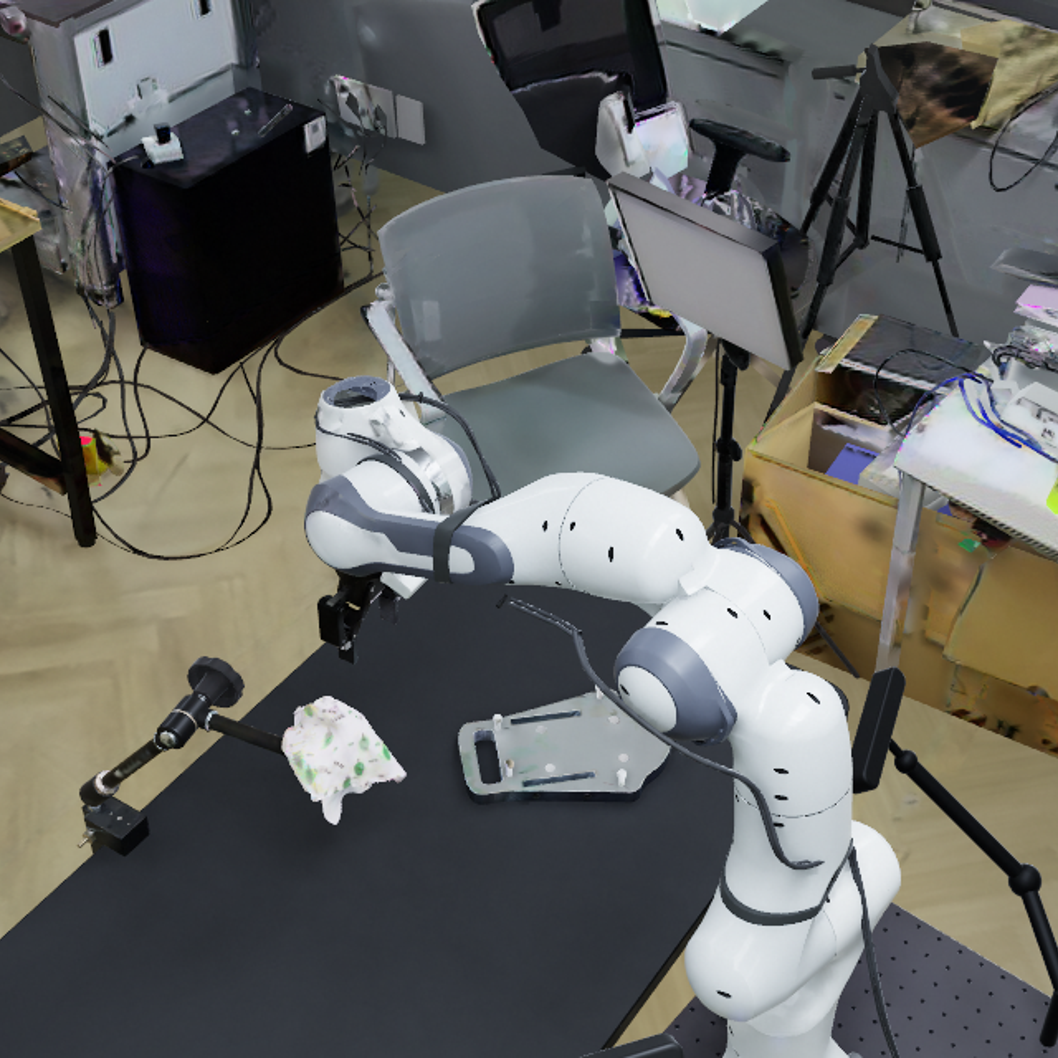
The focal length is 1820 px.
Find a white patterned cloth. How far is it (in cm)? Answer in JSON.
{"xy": [343, 739], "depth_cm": 208.4}
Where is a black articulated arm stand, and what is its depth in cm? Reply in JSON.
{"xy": [227, 685], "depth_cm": 220.3}
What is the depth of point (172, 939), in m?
2.19
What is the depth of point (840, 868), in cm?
174.8
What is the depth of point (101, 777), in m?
2.24
